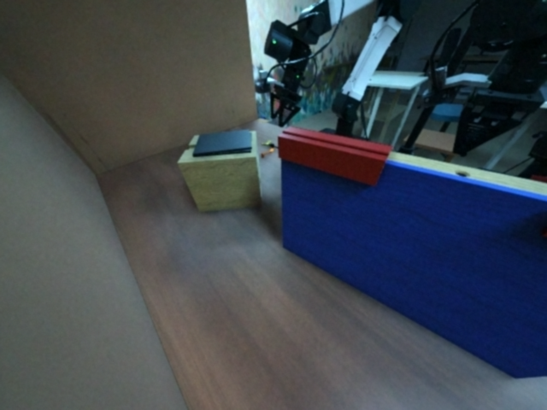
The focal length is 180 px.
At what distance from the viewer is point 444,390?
0.223 meters

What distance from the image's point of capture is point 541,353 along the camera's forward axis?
187mm

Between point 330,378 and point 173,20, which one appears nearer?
point 330,378

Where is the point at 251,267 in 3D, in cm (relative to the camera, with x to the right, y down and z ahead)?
(-4.4, 12.6, 35.7)

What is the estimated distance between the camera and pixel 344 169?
191 millimetres

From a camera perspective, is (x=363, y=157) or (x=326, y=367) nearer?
(x=363, y=157)

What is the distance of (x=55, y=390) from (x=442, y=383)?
1.264 ft

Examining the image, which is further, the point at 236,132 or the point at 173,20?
the point at 173,20

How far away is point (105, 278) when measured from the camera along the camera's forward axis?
24.8 centimetres

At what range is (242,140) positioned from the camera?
1.402 feet

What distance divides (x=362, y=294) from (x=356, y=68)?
64.8 centimetres

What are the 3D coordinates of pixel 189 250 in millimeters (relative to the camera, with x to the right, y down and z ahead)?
(-187, 101, 394)

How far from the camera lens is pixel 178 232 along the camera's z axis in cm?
43.3

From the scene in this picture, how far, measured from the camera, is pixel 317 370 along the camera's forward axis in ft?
0.795

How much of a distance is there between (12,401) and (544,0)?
47.9cm

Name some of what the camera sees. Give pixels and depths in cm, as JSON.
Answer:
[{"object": "wooden crate", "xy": [205, 172], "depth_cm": 40.2}, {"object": "black rectangular slab", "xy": [236, 143], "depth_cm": 41.4}]

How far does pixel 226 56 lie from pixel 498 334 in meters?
1.084

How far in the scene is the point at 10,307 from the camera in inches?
4.44
